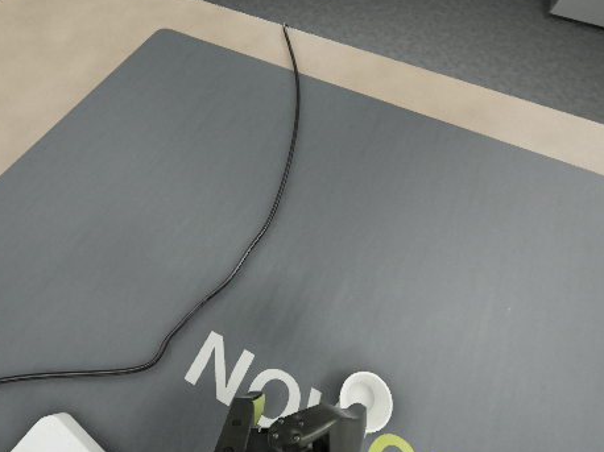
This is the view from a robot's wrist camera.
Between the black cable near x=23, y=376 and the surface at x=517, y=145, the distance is 20 inches.
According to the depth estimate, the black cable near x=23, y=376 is 9 inches from the camera.
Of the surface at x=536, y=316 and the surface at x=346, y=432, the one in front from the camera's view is the surface at x=346, y=432.
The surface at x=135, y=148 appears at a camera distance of 13 inches.
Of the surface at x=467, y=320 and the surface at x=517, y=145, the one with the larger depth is the surface at x=517, y=145.
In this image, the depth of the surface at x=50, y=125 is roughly 14 inches.
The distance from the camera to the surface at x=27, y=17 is 17 inches.
